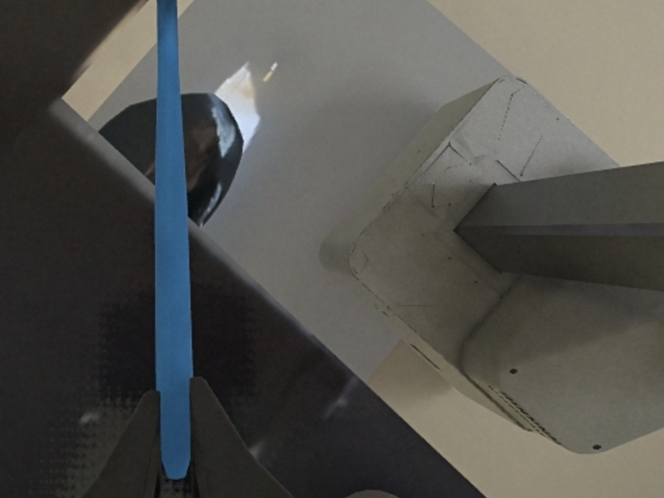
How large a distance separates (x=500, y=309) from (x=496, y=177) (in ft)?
0.797

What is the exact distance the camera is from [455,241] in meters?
1.022

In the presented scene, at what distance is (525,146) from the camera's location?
1.055m

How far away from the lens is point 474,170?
40.36 inches

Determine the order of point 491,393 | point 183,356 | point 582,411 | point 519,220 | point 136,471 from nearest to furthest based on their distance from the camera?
point 136,471, point 183,356, point 519,220, point 582,411, point 491,393

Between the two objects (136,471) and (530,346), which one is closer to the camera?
(136,471)

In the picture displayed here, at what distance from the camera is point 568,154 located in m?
1.082

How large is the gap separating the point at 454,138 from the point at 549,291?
306mm

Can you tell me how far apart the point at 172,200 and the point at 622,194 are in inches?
28.95

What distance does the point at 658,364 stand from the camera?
88.4 centimetres

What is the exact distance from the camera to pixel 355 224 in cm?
103.2

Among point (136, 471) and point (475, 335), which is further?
point (475, 335)

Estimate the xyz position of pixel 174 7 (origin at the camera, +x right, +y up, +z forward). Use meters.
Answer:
(-0.035, 0.054, 0.102)

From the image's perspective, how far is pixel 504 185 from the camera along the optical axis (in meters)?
0.999

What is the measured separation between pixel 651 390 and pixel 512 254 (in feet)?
0.850

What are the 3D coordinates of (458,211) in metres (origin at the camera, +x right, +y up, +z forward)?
(0.217, 0.074, 1.022)

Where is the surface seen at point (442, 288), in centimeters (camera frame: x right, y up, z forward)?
(18.5, -6.9, 101.4)

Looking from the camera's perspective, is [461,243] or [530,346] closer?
[530,346]

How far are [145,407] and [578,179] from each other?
840 mm

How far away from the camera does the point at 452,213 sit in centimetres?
101.8

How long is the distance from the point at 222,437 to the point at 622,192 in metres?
0.756

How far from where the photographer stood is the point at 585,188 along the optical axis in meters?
0.804

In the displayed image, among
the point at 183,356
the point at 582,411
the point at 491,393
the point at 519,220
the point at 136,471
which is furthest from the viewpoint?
the point at 491,393
